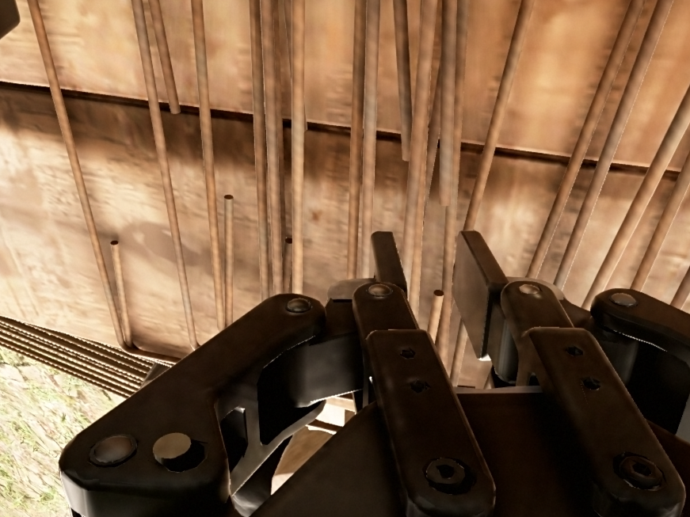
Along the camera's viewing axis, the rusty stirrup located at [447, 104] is 6.0 inches out.
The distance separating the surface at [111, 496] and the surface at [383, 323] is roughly 2.2 inches.
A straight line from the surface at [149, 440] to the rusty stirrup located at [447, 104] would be 4.4 inches long.
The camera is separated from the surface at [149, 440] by 3.3 inches.
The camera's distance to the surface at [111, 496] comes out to 3.1 inches.
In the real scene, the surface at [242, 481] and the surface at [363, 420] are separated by 1.3 inches, point to point.
